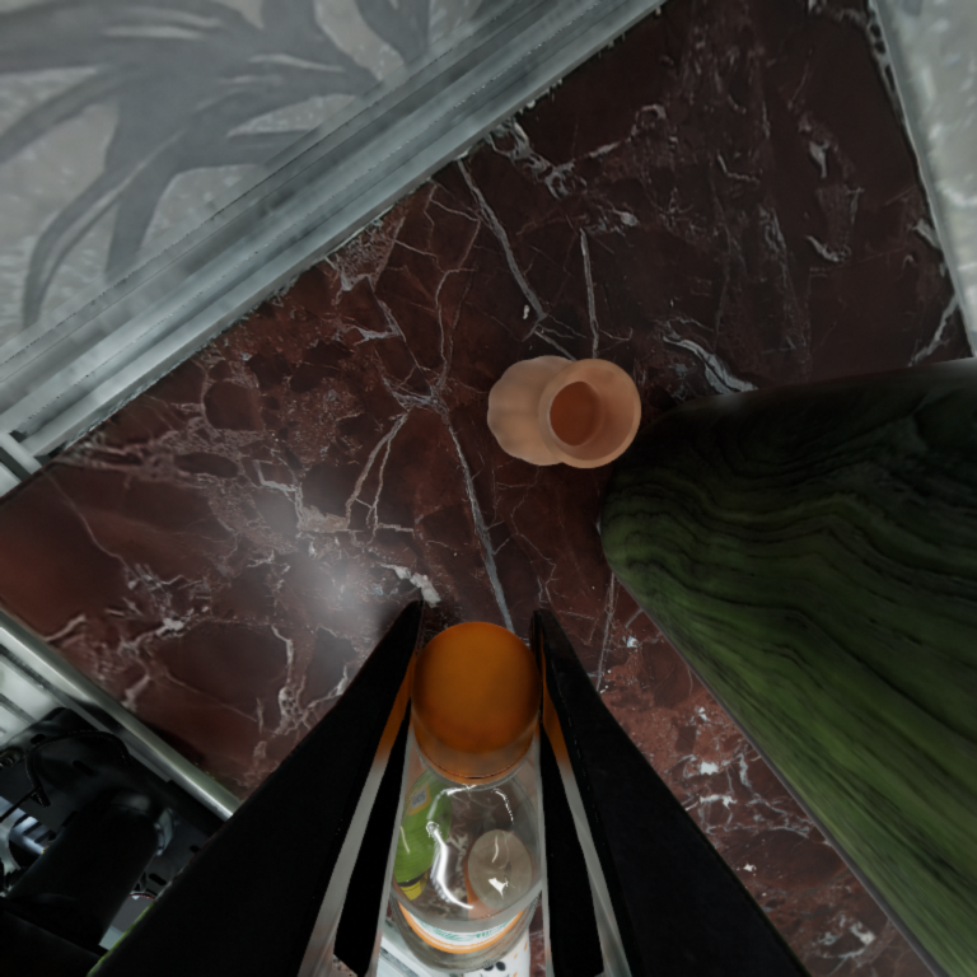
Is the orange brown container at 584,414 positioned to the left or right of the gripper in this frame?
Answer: The answer is right.
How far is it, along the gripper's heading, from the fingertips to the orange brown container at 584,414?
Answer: Something like 0.148 meters.
